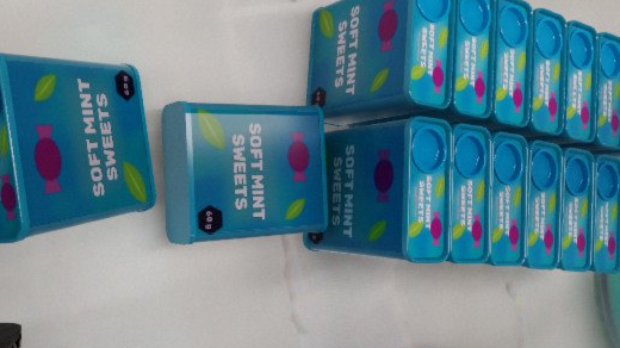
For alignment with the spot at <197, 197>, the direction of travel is right.
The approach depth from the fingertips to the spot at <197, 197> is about 16.8 cm.
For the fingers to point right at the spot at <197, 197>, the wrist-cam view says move down.
